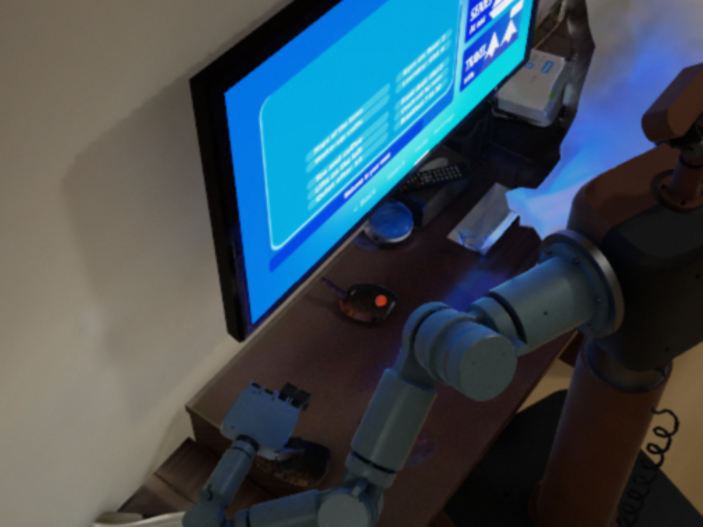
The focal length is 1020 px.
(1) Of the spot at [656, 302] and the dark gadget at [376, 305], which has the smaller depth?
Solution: The spot at [656, 302].
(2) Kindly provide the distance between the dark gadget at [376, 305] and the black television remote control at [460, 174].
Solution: About 0.4 metres.
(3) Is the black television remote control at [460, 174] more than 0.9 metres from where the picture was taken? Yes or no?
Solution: Yes.
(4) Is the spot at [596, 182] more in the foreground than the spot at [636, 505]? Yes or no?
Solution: Yes.
